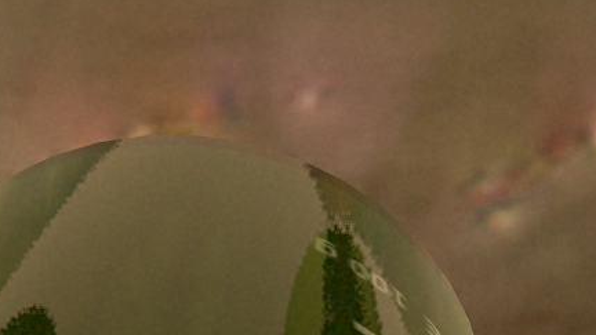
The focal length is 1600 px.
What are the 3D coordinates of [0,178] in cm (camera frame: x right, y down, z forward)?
(-4.1, 0.2, 21.7)

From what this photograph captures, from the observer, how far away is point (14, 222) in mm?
107

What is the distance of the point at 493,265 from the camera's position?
233 millimetres

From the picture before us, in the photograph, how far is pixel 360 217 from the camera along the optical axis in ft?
0.375

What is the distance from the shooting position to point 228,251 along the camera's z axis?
0.325ft

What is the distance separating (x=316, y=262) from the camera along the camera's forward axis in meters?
0.102

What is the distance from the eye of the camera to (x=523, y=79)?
219 mm

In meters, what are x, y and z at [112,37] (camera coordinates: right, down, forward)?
(-0.024, -0.017, 0.209)

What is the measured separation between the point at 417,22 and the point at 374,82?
0.010m

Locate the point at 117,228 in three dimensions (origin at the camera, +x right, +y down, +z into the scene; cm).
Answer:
(-1.1, 0.4, 10.1)

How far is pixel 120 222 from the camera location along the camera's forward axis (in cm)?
10.2

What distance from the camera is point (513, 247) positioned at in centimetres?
23.2

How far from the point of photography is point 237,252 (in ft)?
0.326
